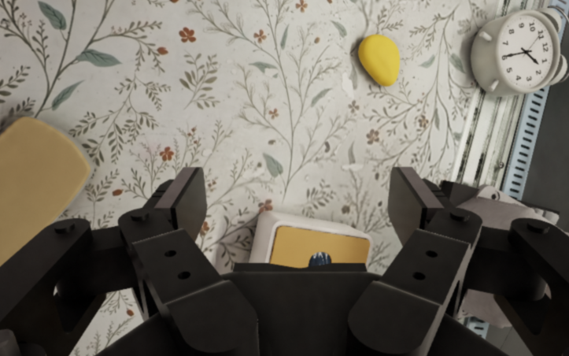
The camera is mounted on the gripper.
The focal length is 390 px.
<question>Could you estimate how far the white alarm clock at (522, 35) is from the camera?</question>
<answer>About 49.1 centimeters.</answer>
<question>I need to know: is the rectangular box at (258, 253) over 77 centimeters from the camera?</question>
<answer>Nope.</answer>
<question>Where along the depth axis is the surface at (137, 231), counting from the camera?</question>
<answer>Maybe 10.2 centimeters.</answer>
<question>Which is the more faraway one, the surface at (343, 61) or the surface at (424, 336)?</question>
<answer>The surface at (343, 61) sits farther back.</answer>
<question>For this image, determine the depth of the surface at (438, 178).</question>
<answer>Somewhere near 52.5 centimeters.</answer>
